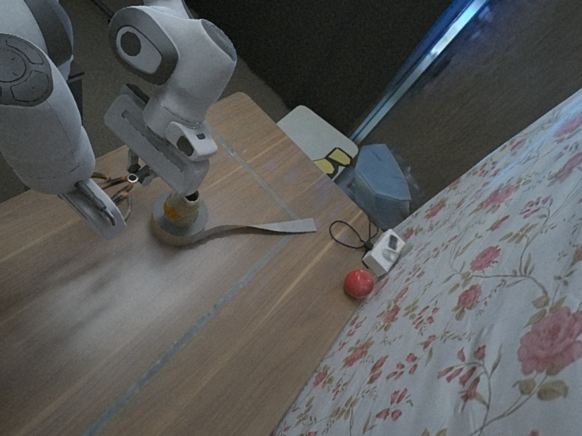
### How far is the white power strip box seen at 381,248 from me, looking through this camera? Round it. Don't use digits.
one hundred twelve centimetres

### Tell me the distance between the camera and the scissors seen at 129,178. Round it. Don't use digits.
sixty-eight centimetres

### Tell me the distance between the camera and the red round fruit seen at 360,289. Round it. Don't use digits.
one hundred centimetres

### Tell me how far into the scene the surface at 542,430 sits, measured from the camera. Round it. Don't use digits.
thirty-one centimetres

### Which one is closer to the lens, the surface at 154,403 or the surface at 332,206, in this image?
the surface at 154,403

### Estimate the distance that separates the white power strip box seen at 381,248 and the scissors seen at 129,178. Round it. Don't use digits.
seventy-two centimetres

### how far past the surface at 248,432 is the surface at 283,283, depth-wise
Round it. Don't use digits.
twenty centimetres

